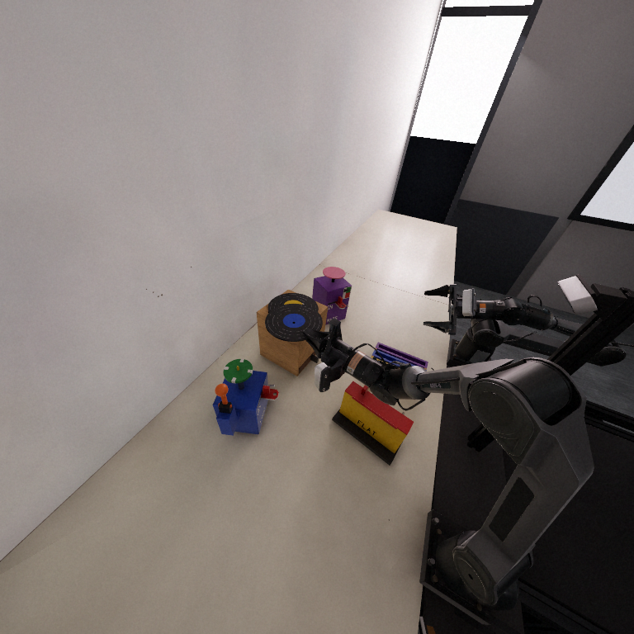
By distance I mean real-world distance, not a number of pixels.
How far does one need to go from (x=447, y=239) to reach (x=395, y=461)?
173.0 cm

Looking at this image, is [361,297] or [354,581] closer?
[354,581]

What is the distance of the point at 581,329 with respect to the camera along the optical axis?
0.41 metres

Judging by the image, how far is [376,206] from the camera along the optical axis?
2.19 metres

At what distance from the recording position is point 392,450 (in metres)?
0.61

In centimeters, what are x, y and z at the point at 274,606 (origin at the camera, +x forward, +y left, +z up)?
(41.8, 7.2, -49.0)

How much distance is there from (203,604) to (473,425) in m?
0.72

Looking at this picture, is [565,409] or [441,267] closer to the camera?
[565,409]

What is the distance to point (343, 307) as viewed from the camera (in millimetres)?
905

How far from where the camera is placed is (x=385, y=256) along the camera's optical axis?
1.53 m

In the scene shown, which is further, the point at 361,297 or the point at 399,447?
the point at 361,297

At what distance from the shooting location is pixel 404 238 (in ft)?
5.85

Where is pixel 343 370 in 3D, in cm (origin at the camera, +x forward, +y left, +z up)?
(54.4, -5.9, -11.7)

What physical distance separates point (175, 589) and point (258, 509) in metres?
0.17

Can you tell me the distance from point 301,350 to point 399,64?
73.10 inches

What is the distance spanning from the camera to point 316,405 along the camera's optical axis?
711 millimetres

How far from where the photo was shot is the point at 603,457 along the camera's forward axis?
0.67 metres
